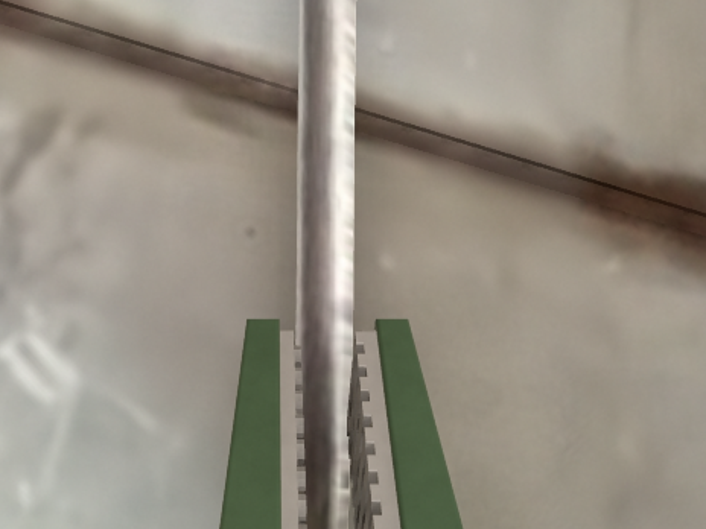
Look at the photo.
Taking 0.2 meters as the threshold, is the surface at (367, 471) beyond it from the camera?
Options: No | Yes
No
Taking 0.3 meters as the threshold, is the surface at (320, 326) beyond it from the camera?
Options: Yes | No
No
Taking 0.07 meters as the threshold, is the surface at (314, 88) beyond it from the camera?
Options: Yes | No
Yes
